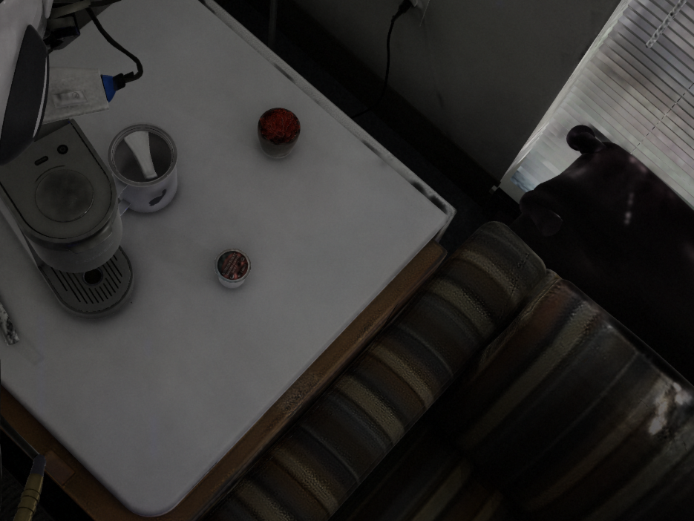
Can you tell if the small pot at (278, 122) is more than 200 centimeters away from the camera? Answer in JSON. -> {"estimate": false}
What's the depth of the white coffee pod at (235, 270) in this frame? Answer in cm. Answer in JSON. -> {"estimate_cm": 139}
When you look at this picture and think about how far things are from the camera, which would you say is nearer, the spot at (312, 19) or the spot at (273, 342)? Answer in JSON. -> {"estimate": "spot at (273, 342)"}
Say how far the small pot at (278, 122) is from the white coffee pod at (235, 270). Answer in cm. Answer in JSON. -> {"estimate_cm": 23}
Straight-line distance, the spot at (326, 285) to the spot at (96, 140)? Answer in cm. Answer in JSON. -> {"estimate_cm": 39}
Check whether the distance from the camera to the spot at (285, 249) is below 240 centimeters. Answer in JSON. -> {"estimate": true}
